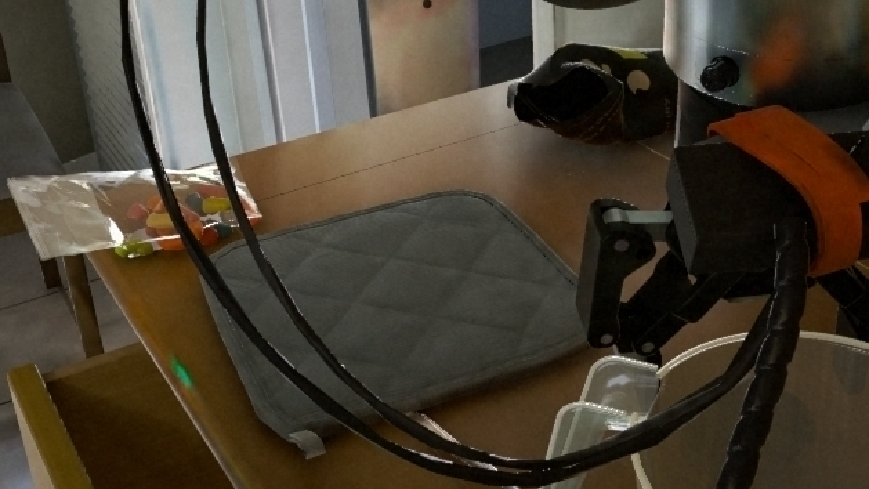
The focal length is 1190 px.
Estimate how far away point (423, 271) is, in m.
0.73
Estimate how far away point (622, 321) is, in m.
0.50
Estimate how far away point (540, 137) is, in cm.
92.9
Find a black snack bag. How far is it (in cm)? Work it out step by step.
Pixel: (567, 84)
Edges: (589, 143), (596, 44)
Size in the image = sqrt((596 - 589)**2 + (143 - 44)**2) = 99 px
True size ~ 7.4 cm
Depth = focal length * true size / size in the image = 1190 * 7.4 / 99 = 88.9 cm
